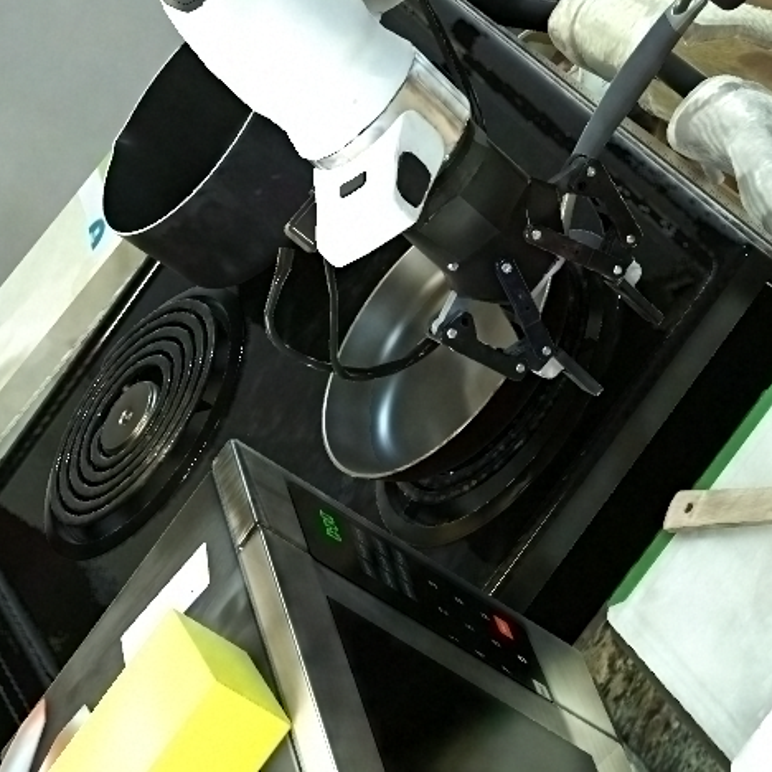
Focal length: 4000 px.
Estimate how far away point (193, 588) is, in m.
2.241
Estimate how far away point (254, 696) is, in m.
2.073
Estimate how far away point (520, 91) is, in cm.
277.3
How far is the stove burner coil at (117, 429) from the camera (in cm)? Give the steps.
True size ≈ 19.5 cm
Endpoints: (51, 507), (214, 316)
Size in the image = √((214 - 51)² + (507 - 316)²) = 251 px
Depth = focal length · true size / size in the image = 4000 · 19.5 / 251 = 310.8 cm
